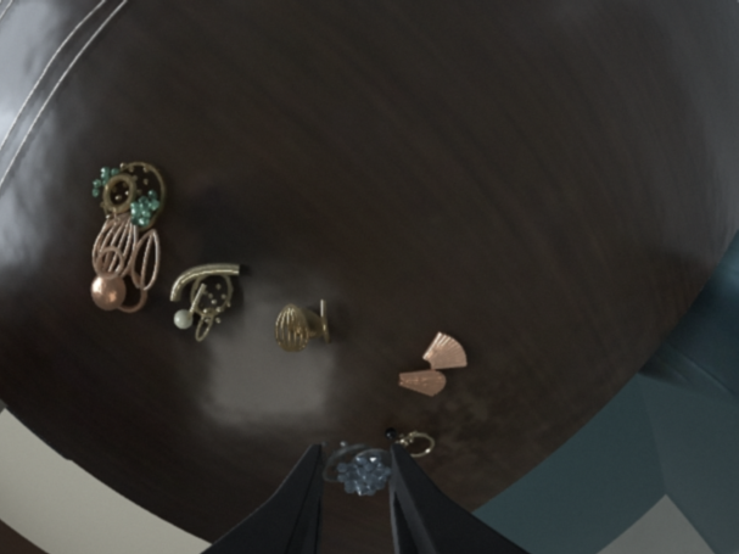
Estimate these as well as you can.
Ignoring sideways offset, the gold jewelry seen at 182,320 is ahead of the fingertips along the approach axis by 1.5 in.
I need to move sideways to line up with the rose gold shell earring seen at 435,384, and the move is 1.5 in right.
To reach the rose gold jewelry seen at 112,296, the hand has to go left.
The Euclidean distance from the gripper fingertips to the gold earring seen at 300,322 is 2.1 in.
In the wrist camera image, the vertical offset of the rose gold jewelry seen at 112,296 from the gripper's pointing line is 1.7 in up.
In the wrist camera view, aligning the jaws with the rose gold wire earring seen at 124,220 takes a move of 3.4 in left and 2.8 in up.
